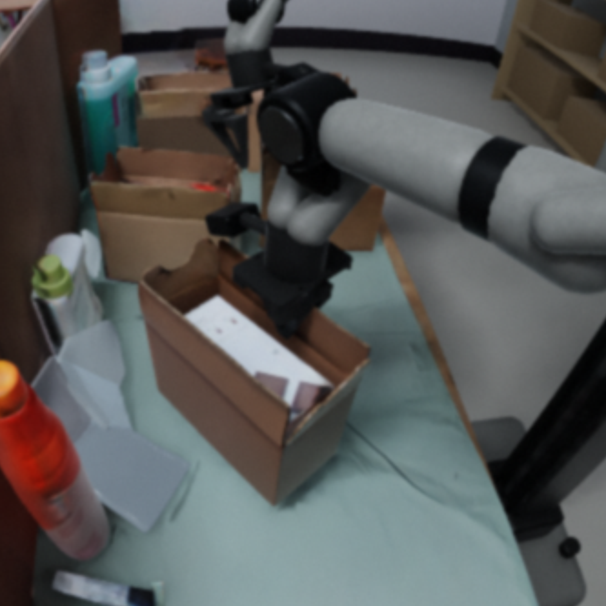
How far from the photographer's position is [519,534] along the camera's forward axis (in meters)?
0.912

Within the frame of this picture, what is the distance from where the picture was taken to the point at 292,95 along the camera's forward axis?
37.2cm

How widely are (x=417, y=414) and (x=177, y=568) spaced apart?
15.33 inches

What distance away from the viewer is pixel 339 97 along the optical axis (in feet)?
1.260

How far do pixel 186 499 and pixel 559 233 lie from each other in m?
0.542

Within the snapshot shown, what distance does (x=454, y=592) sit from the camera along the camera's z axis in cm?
57.7

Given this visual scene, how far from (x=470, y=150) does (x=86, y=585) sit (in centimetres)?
57.5

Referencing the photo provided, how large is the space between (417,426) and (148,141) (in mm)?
762

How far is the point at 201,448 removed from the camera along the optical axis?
68.7 cm

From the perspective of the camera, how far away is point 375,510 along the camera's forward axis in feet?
2.123

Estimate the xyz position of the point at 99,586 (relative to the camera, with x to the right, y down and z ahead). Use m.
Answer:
(-0.229, 0.315, 0.530)

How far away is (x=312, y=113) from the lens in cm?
37.0

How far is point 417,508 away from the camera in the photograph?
653mm

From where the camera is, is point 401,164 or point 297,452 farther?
point 297,452

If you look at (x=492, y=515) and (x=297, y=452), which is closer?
(x=297, y=452)

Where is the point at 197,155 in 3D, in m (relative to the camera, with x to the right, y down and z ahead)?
(-0.164, -0.233, 0.836)

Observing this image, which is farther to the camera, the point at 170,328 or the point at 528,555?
the point at 528,555
